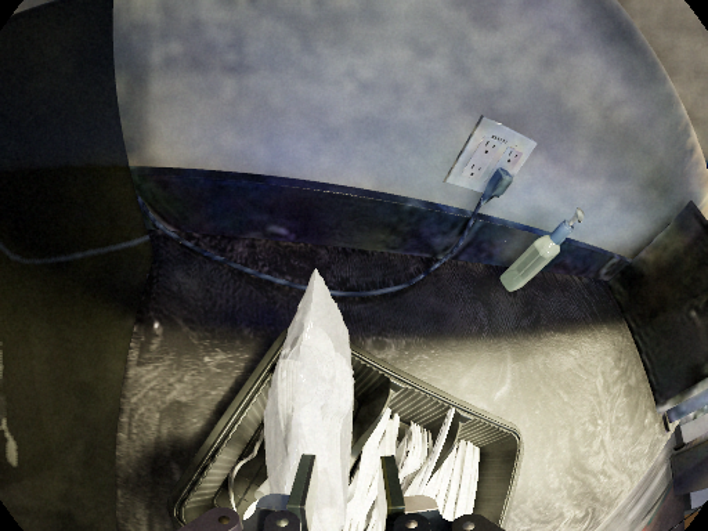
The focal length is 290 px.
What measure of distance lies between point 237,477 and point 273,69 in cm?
42.1

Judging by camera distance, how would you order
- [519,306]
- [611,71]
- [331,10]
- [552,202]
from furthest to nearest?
1. [519,306]
2. [552,202]
3. [611,71]
4. [331,10]

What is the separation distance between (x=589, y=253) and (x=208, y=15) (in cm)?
85.4

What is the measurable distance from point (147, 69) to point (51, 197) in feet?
0.639

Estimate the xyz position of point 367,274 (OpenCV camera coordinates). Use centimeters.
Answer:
(2.0, 1.4, 44.3)

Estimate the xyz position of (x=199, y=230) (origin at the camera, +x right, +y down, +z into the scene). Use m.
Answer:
(-0.230, -0.053, 0.392)

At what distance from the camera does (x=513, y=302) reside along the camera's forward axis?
505mm

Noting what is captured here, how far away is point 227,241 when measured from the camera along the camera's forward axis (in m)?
0.405

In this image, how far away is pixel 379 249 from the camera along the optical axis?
0.475m

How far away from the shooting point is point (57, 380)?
0.392 ft

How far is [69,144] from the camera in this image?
0.122m

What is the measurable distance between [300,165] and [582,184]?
1.620ft

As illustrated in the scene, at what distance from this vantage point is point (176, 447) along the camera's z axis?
22.6 cm

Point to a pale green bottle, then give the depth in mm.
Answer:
[517, 278], 489 mm

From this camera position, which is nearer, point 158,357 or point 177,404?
point 177,404

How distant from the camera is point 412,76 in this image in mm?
270

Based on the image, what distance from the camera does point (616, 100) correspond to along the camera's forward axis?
266 millimetres

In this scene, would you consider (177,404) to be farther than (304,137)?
No
